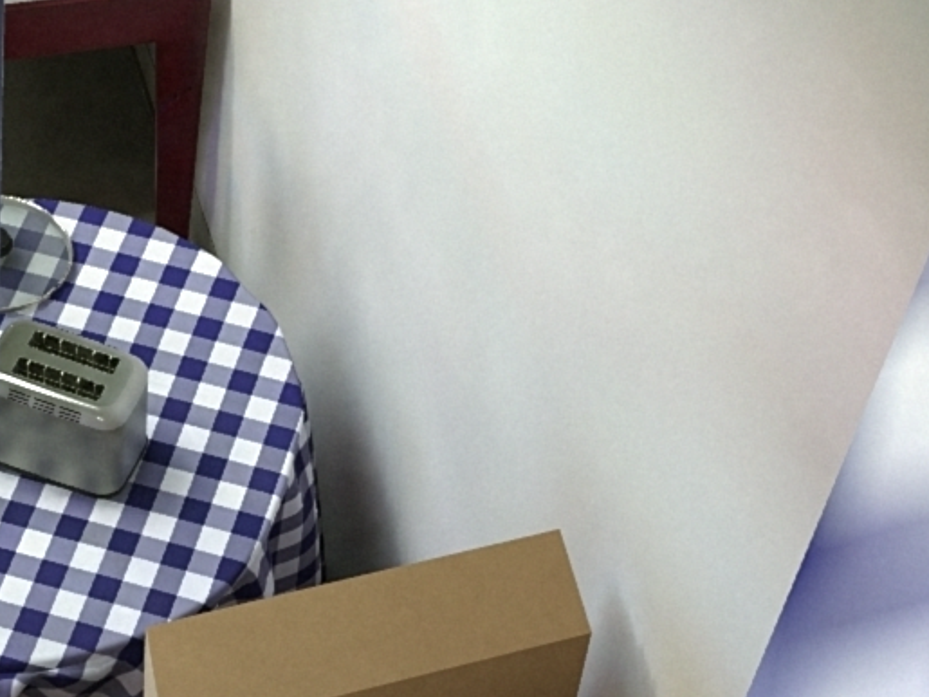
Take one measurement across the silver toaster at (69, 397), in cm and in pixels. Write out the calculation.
True size ≈ 22.6 cm
Endpoints: (42, 481), (90, 338)
Size in pixels = √((90 − 42)² + (481 − 338)²) = 151 px
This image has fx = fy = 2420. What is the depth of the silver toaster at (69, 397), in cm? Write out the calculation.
Distance = focal length × true size / size in pixels = 2420 × 22.6 / 151 = 362.2 cm
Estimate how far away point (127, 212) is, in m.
5.036
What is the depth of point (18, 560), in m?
3.462
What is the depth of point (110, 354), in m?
3.481
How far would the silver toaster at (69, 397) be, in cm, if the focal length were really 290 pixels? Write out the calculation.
Distance = focal length × true size / size in pixels = 290 × 22.6 / 151 = 43.4 cm
